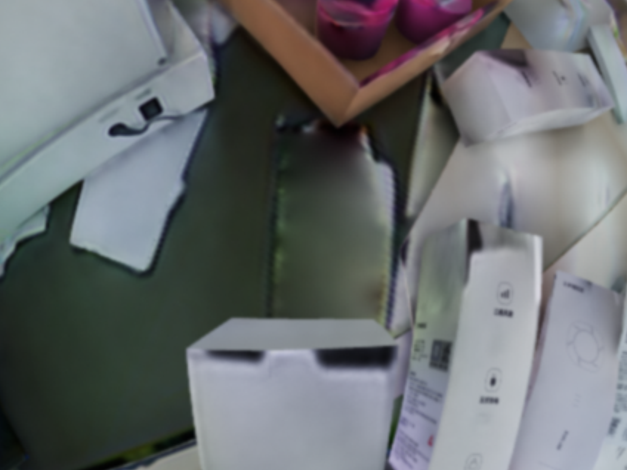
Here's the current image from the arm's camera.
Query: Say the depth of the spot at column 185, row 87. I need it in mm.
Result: 228
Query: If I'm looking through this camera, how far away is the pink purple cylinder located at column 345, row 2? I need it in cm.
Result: 22.1
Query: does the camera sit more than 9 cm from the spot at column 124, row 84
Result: yes
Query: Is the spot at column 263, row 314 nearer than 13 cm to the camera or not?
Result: no
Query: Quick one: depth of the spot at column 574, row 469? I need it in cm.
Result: 14.5
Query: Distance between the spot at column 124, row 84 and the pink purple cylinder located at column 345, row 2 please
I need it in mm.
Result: 170
